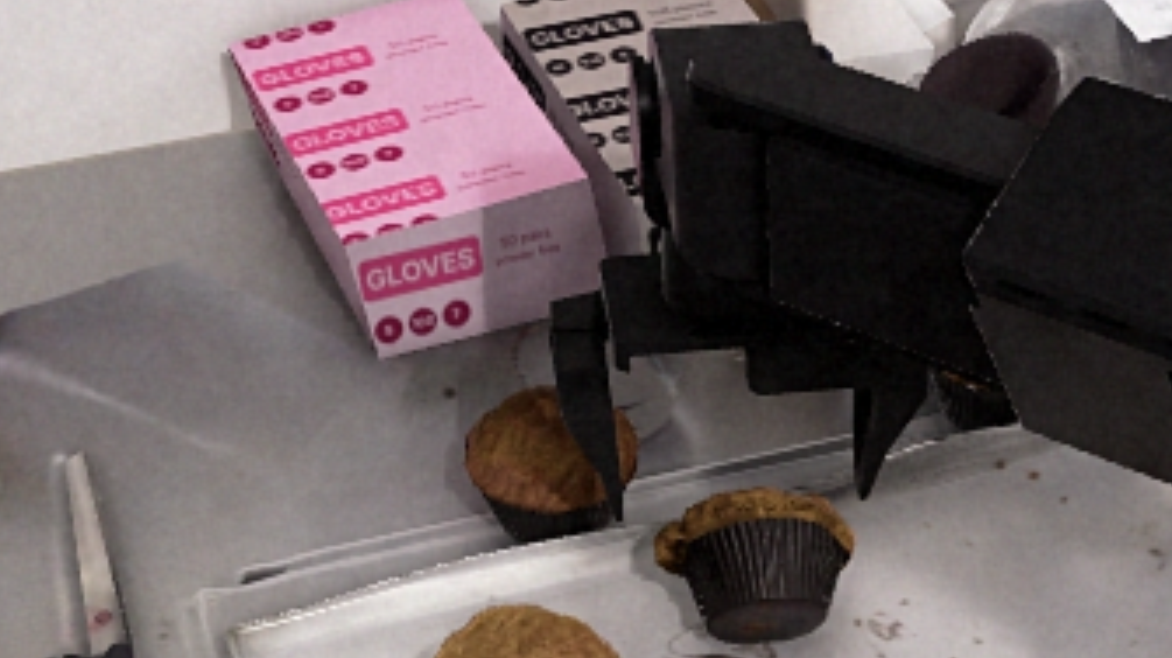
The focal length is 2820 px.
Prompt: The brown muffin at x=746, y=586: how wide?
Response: 0.07 m.

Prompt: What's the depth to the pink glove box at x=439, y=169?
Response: 1.32 m.

